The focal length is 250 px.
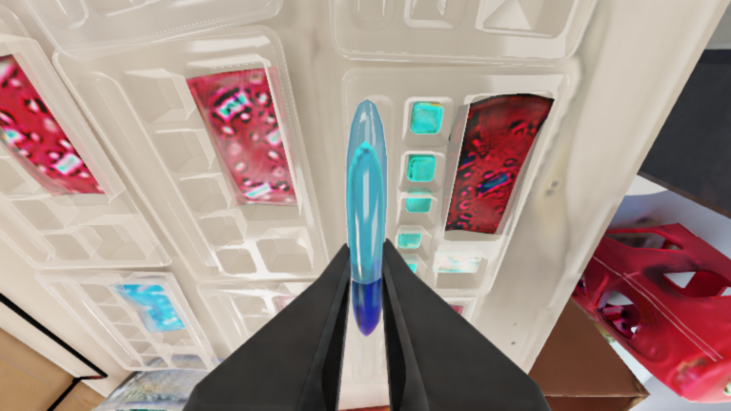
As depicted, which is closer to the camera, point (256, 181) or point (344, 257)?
point (344, 257)

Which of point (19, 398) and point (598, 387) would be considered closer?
point (19, 398)

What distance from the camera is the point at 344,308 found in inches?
3.86

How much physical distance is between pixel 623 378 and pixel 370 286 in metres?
0.86

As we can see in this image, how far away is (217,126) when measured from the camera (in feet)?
0.40

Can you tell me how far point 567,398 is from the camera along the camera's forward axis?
30.59 inches

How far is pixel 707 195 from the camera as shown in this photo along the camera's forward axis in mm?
215

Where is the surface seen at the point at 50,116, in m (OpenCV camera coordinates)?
(-0.162, -0.046, 0.126)

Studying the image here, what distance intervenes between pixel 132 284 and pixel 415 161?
0.24 metres

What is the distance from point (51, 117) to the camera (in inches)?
4.99

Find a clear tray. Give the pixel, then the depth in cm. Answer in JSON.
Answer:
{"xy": [61, 231], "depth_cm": 16.1}

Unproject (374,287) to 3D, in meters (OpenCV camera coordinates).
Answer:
(0.004, 0.039, 0.115)

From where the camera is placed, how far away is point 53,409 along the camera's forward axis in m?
0.28

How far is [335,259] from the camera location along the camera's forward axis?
9.3 centimetres

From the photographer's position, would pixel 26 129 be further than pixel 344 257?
Yes

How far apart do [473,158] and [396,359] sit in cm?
10.1

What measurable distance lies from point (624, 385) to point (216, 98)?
94.5cm

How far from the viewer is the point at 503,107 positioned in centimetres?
11.6
